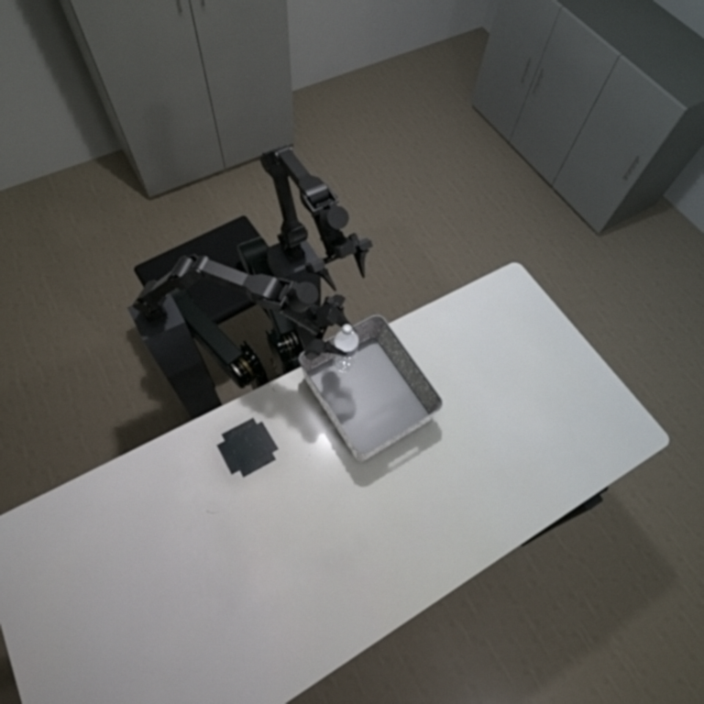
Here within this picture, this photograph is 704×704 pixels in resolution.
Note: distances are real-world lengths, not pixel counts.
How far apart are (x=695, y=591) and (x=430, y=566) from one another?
4.849ft

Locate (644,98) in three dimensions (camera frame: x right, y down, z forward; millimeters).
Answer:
(1303, -1127, 2399)

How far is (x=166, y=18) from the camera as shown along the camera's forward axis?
2.249 meters

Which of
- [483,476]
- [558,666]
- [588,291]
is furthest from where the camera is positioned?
[588,291]

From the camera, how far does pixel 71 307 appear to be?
266.0 cm

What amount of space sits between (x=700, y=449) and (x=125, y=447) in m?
2.599

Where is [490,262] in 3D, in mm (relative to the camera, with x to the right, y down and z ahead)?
(749, -482, 2910)

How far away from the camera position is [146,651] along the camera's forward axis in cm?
131.1

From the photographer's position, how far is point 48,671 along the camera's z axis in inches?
50.47

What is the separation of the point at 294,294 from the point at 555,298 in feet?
6.417

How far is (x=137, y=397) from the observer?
2.464 m

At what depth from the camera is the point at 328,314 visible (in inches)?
51.94

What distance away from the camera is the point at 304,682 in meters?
1.297

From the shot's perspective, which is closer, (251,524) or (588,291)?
(251,524)

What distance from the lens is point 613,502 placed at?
2350mm

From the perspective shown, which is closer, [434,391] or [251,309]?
[434,391]

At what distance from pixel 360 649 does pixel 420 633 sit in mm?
862
